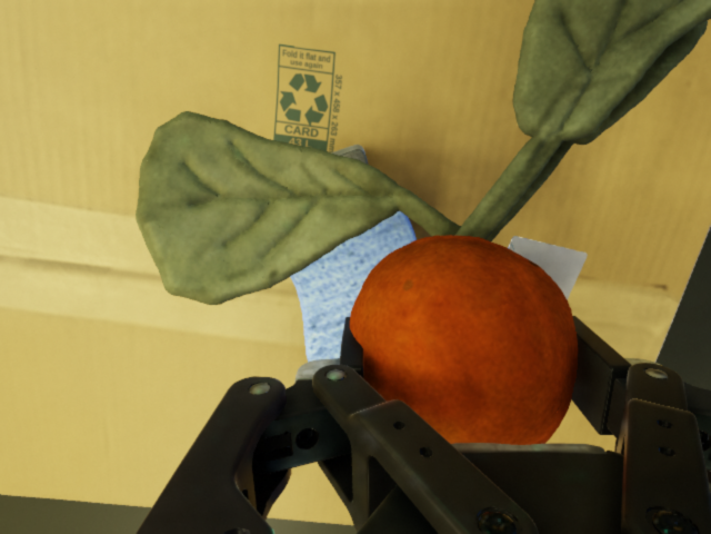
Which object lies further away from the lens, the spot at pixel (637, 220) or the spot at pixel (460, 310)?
The spot at pixel (637, 220).
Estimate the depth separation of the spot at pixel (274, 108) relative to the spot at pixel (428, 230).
7.8 centimetres.
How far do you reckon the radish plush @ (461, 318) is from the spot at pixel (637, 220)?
19.2 centimetres.
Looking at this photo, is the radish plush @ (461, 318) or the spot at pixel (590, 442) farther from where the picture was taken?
The spot at pixel (590, 442).
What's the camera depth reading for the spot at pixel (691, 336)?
57.7 centimetres.
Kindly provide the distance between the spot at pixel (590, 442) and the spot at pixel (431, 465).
28.1 centimetres.
